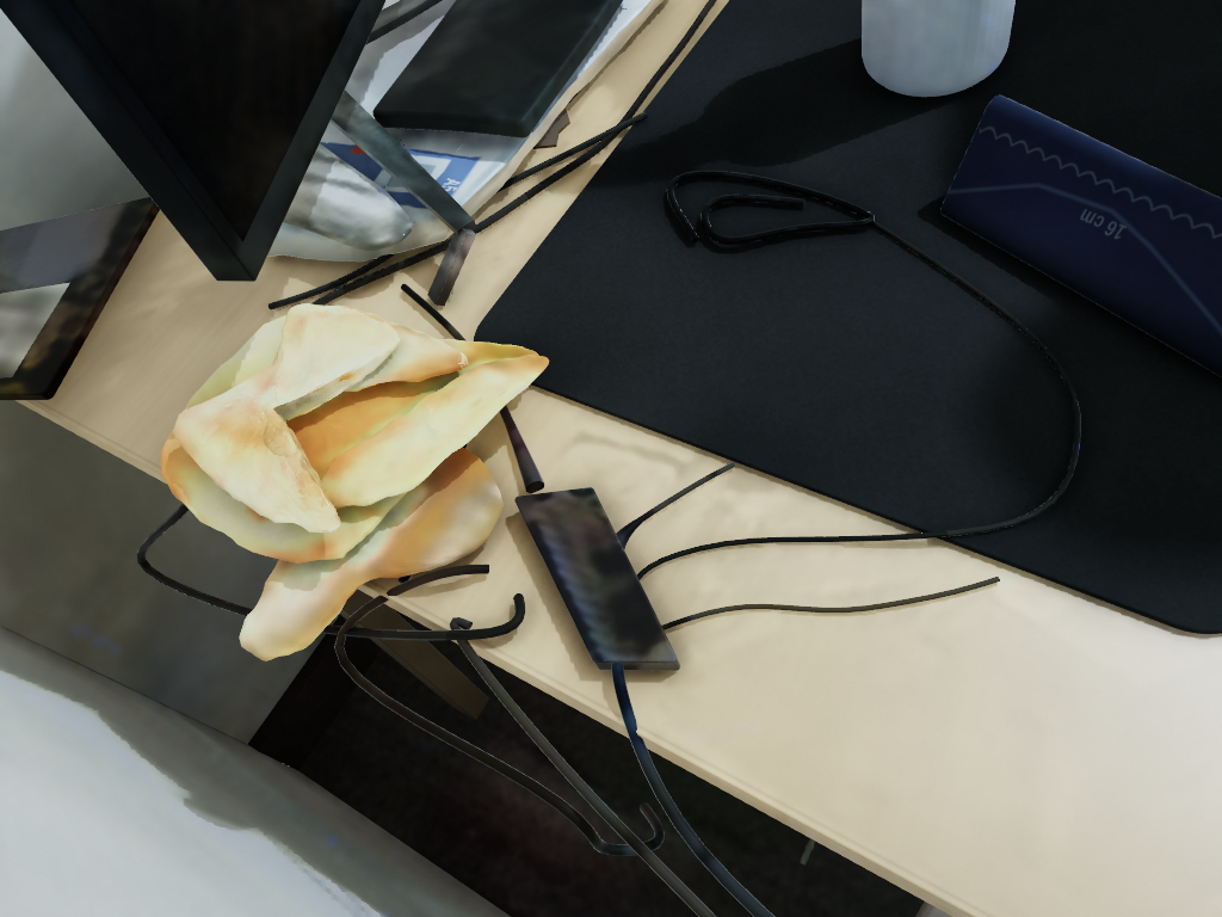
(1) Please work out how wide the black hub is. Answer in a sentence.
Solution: A gripper closing on the black hub needs an opening of about 0.035 metres.
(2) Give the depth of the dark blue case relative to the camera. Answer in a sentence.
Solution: The range from the camera to the dark blue case is 0.454 metres.
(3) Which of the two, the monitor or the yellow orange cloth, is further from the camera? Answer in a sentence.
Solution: From the camera's viewpoint, the farther of the monitor and the yellow orange cloth is the yellow orange cloth.
